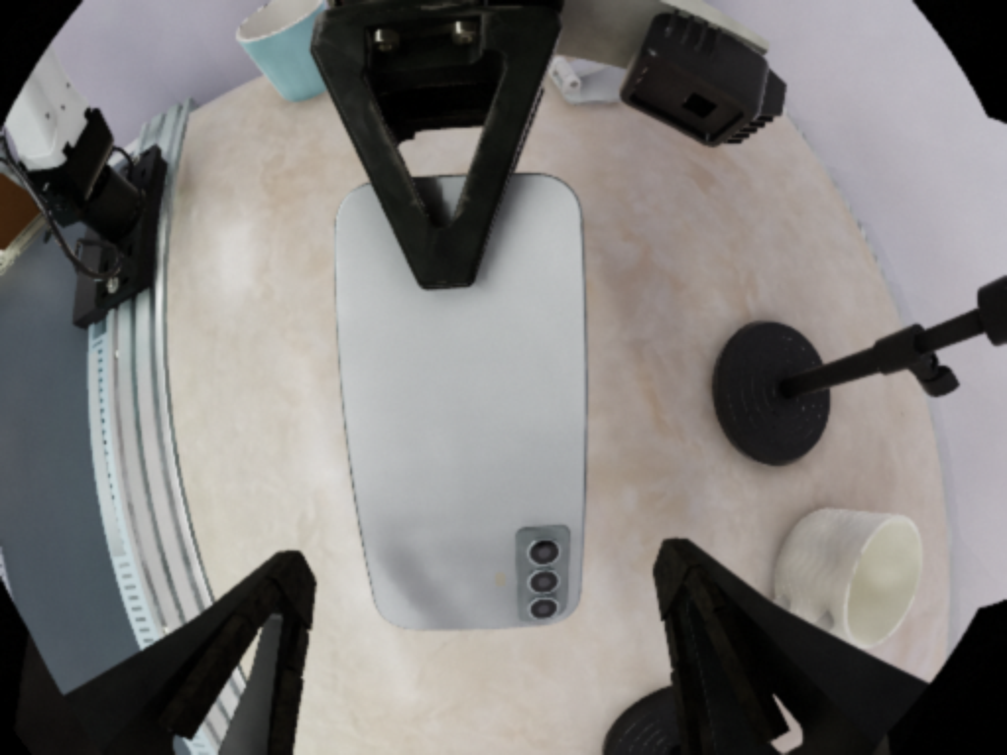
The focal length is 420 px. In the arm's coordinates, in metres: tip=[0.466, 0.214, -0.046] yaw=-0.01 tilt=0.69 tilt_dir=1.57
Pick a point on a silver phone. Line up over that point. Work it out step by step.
Silver phone: pixel (441, 443)
Spot straight below the gripper: (485, 549)
Gap right in the picture ≈ -0.010 m
Gap up in the picture ≈ 0.034 m
Picture right, in the arm's axes = (cos(yaw), sin(yaw)) = (cos(-0.01), sin(-0.01)) = (1.000, -0.010)
Picture up, in the arm's axes = (-sin(yaw), cos(yaw)) = (0.010, 1.000)
Move = gap right · picture right + gap up · picture up = -0.010 · (1.000, -0.010) + 0.034 · (0.010, 1.000) = (-0.010, 0.034) m
Goal = tip + move = (0.466, 0.214) + (-0.010, 0.034) = (0.456, 0.248) m
Length of the move = √((-0.010)² + 0.034²) = 0.035 m
Lined up before the move (within 0.02 m)? 0.035 ≥ 0.02, so no
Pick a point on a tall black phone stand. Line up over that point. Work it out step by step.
Tall black phone stand: pixel (750, 378)
Spot straight below the gripper: (485, 549)
Gap right in the picture ≈ 0.187 m
Gap up in the picture ≈ 0.071 m
Picture right, in the arm's axes = (cos(yaw), sin(yaw)) = (cos(-0.01), sin(-0.01)) = (1.000, -0.010)
Picture up, in the arm's axes = (-sin(yaw), cos(yaw)) = (0.010, 1.000)
Move = gap right · picture right + gap up · picture up = 0.187 · (1.000, -0.010) + 0.071 · (0.010, 1.000) = (0.188, 0.069) m
Goal = tip + move = (0.466, 0.214) + (0.188, 0.069) = (0.654, 0.283) m
Length of the move = √(0.188² + 0.069²) = 0.200 m
Lined up before the move (within 0.02 m)? 0.200 ≥ 0.02, so no
